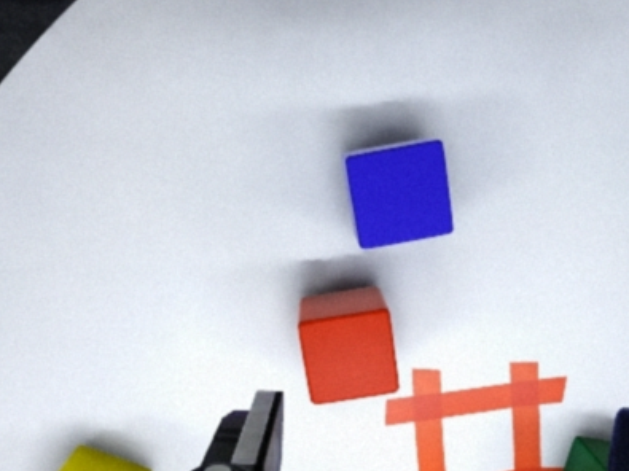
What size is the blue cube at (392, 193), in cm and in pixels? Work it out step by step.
Actual size ≈ 5.1 cm
Endpoints: (349, 201), (448, 184)
Size in the image = √((448 - 349)² + (201 - 184)²) = 100 px
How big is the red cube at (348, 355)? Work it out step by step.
Actual size ≈ 6.6 cm
Endpoints: (339, 291), (355, 399)
Size in the image = √((355 - 339)² + (399 - 291)²) = 109 px
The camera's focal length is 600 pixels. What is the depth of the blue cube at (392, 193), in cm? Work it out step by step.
Distance from the camera = focal length × actual size / size in the image = 600 × 5.1 / 100 = 30.6 cm
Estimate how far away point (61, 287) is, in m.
0.358
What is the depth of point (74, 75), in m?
0.330
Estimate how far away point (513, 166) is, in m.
0.356
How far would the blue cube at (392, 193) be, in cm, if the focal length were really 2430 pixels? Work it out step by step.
Distance from the camera = focal length × actual size / size in the image = 2430 × 5.1 / 100 = 123.9 cm
